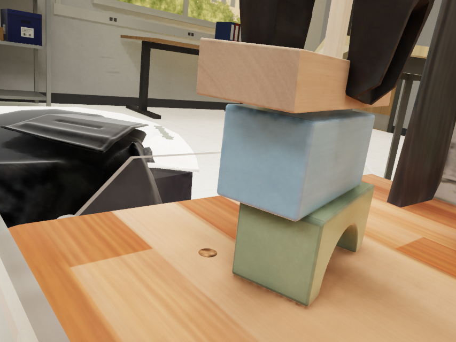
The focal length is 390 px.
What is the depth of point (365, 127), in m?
0.14
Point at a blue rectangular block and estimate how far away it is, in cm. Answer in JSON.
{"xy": [261, 171], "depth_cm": 11.2}
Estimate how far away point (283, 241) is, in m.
0.12
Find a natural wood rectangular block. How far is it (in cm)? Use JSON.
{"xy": [271, 65], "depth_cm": 9.0}
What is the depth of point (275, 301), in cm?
12.3
